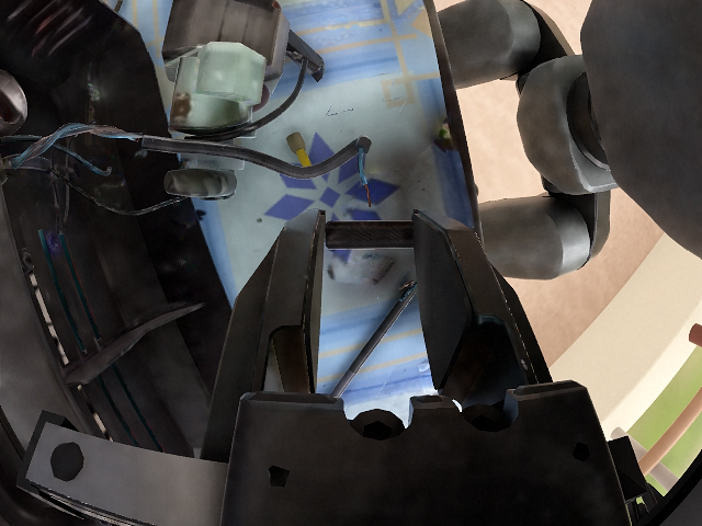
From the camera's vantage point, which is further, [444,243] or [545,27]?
[545,27]

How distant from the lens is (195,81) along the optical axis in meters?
0.14

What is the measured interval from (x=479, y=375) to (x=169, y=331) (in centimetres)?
22.5

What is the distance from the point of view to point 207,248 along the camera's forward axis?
22.9cm

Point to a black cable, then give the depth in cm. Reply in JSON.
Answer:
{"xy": [153, 143], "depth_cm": 13.9}

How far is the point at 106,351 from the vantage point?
16.5cm

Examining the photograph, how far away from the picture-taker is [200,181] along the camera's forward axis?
0.533 feet

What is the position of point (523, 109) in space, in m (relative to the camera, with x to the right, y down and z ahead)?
(0.170, -0.152, 0.310)

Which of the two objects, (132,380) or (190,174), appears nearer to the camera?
(190,174)

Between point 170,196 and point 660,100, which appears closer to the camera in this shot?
point 660,100

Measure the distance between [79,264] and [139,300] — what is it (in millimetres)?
52

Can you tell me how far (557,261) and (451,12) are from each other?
287 mm

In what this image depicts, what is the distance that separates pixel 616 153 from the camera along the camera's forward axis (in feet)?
0.61

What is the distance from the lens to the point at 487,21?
0.29 meters

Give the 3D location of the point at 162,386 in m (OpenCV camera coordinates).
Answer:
(-0.130, 0.085, 0.219)

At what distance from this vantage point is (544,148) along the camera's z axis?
0.30 metres

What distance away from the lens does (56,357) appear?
13.5 cm
